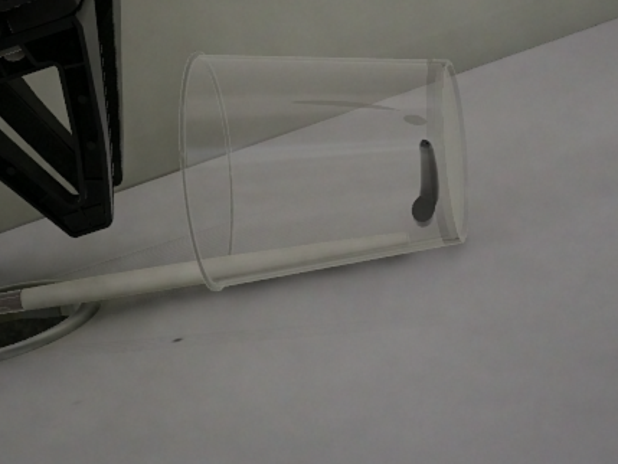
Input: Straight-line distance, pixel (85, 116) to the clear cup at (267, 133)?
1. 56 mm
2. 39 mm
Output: 1
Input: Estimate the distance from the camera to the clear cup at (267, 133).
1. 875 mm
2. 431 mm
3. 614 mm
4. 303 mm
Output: 1
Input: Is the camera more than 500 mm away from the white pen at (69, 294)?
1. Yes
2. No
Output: 1
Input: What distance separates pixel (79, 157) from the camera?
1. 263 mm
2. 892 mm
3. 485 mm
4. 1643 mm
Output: 2
